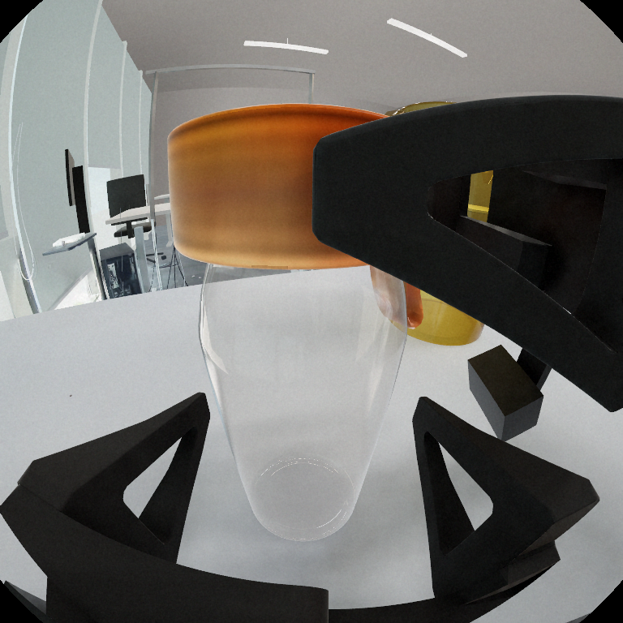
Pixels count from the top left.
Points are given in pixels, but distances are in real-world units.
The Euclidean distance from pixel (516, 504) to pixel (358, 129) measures 7.6 centimeters.
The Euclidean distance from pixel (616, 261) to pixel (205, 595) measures 9.2 centimeters.
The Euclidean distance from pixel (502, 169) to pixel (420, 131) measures 12.3 centimeters.
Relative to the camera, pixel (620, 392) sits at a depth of 3.1 centimeters.
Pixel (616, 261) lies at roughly 3.1 centimeters from the camera.
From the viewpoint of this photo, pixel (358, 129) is 3.0 centimeters away.
